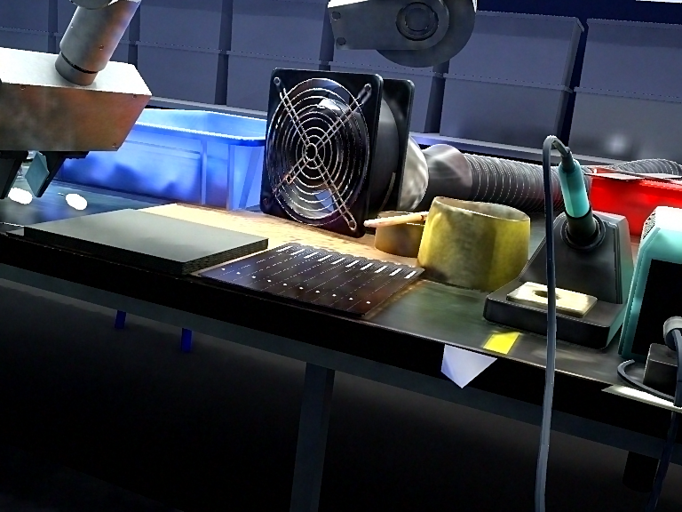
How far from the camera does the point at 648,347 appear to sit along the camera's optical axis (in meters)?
0.458

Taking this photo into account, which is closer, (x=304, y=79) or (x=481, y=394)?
(x=481, y=394)

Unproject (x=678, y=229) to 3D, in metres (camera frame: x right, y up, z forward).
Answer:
(0.216, 0.017, 0.453)

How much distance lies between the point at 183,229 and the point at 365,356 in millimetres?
236

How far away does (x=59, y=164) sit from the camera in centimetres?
72.3

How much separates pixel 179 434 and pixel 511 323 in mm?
1459

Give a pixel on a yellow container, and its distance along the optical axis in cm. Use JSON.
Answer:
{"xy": [477, 250], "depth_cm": 59.6}

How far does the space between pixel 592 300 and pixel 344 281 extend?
18.7 centimetres

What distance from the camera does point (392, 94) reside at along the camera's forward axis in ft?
2.415

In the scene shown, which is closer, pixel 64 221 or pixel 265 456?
pixel 64 221

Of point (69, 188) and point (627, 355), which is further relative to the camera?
point (69, 188)

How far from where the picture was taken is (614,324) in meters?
0.498

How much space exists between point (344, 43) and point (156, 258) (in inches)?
8.73

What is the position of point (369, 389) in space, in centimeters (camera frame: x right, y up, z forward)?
(9.0, -41.9, 221.4)

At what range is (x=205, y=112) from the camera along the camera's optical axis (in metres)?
1.261

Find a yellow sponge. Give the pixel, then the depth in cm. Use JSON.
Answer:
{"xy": [567, 298], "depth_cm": 52.1}

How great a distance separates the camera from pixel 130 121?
718 mm

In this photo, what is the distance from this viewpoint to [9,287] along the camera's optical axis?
276.7 centimetres

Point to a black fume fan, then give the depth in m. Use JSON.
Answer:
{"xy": [344, 184], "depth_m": 0.754}

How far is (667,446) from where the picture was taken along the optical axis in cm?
39.6
